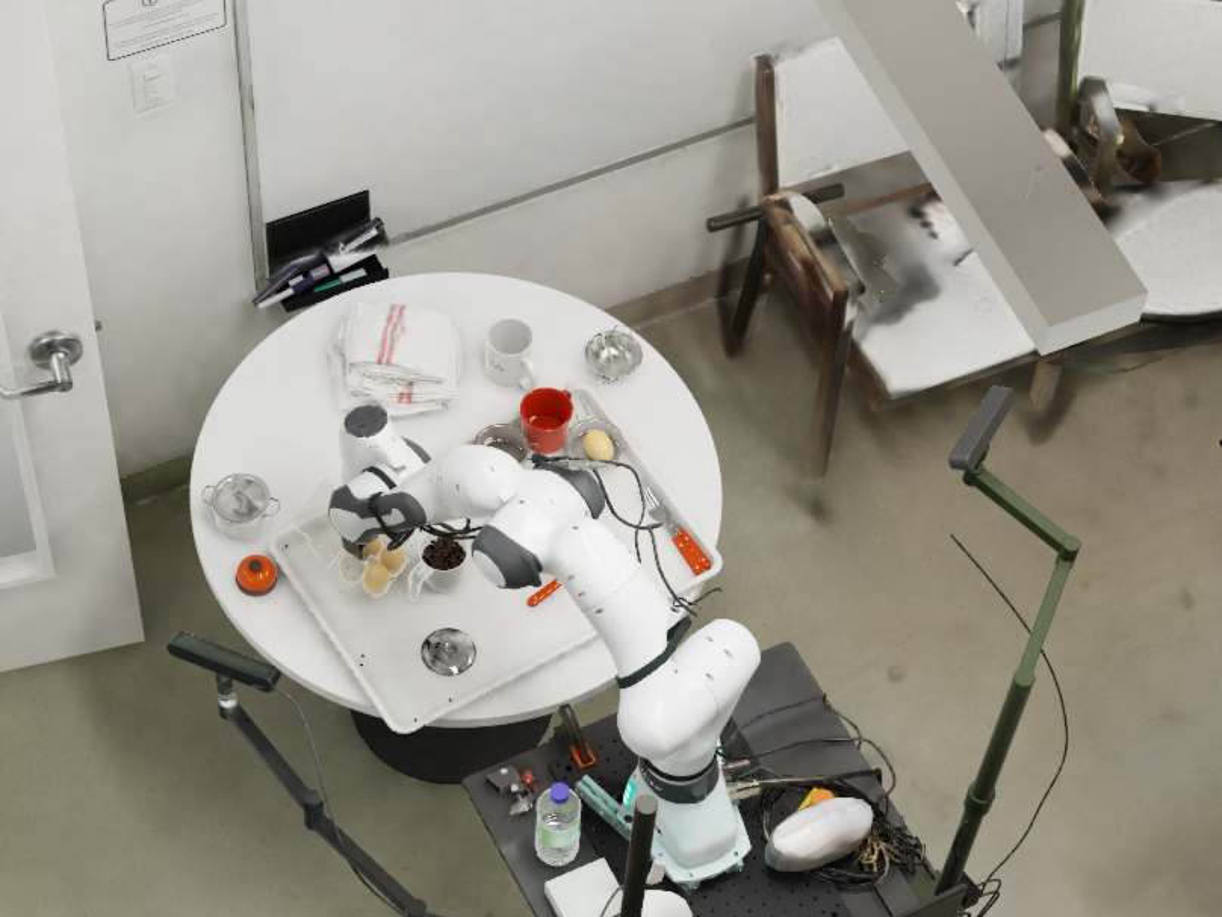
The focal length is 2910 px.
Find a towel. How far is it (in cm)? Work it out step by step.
Pixel: (380, 333)
Opposite edges: (335, 337), (451, 347)
Apparent size = sqrt((451 - 335)**2 + (347 - 337)**2) = 116 px
Real size ~ 20.7 cm
Distance from the camera = focal length * real size / apparent size = 2910 * 20.7 / 116 = 519.3 cm
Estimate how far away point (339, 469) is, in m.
5.004
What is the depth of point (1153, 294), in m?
5.544
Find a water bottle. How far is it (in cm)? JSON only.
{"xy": [557, 811], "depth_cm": 440.1}
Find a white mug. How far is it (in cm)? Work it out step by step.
Pixel: (502, 357)
Opposite edges: (511, 317), (511, 387)
Apparent size = 387 - 317 = 70 px
Real size ~ 12.0 cm
Distance from the camera = focal length * real size / apparent size = 2910 * 12.0 / 70 = 498.9 cm
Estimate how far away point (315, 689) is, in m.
4.819
